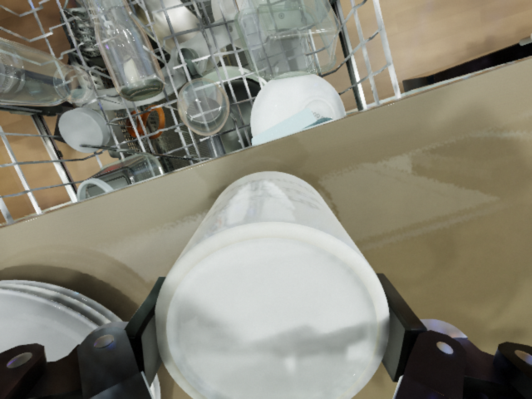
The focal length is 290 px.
Input: How far must you still advance to be level with the clear glass bottle @ (x=47, y=79)? Tell me briefly.
Output: Something like 28.4 centimeters.
Input: How far vertically does the clear glass bottle @ (x=47, y=79) sit from the gripper's forward line, in the gripper's own frame? Answer in a sentence.
Output: That's 13.1 centimeters up, gripper frame.
Input: how much to nudge the hand left or right for the clear glass bottle @ (x=47, y=79)
Tell me briefly.
Output: Should be 28.7 centimeters to the left.
